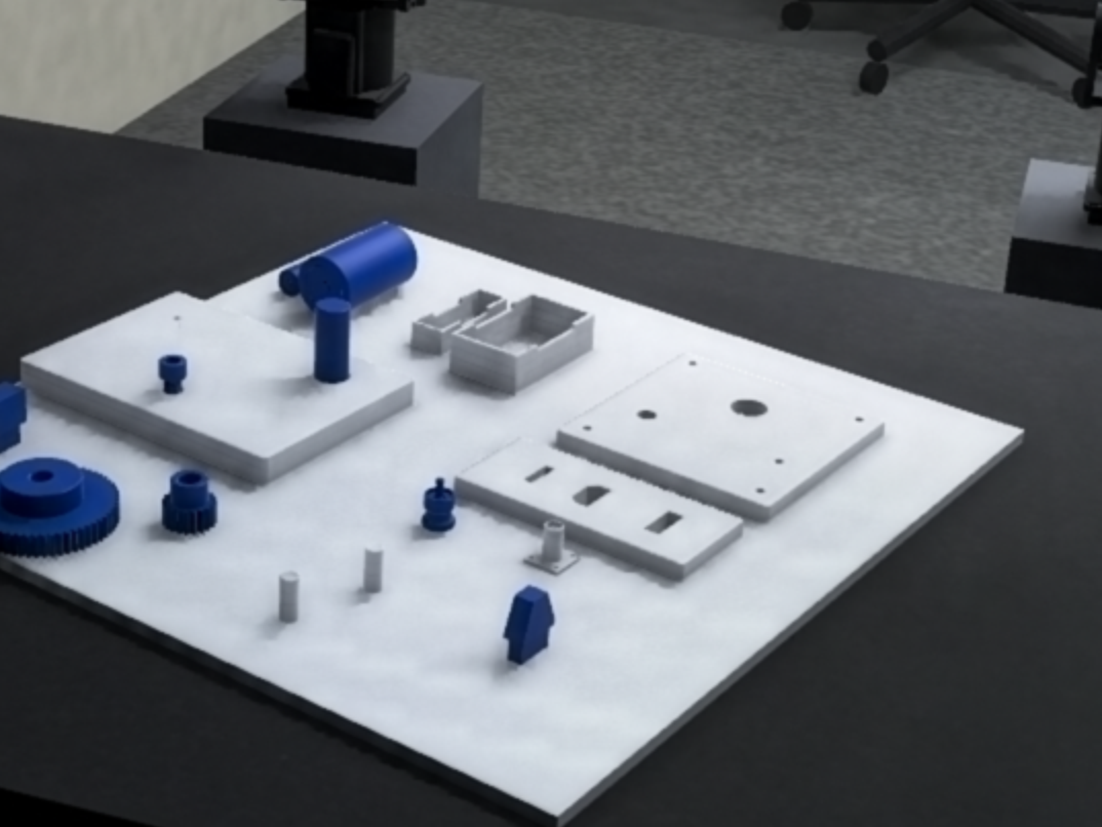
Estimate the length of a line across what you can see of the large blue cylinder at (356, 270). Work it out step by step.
Real size ≈ 6.6 cm
Endpoints: (303, 297), (414, 242)
Size in the image = sqrt((414 - 303)^2 + (297 - 242)^2) = 124 px
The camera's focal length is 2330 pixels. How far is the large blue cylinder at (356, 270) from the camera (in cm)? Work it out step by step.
Distance from the camera = focal length * real size / size in the image = 2330 * 6.6 / 124 = 124.0 cm
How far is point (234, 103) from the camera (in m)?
1.479
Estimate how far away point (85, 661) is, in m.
0.880
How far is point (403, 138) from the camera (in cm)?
143.7
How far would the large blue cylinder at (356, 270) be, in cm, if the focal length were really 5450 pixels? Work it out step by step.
Distance from the camera = focal length * real size / size in the image = 5450 * 6.6 / 124 = 290.1 cm
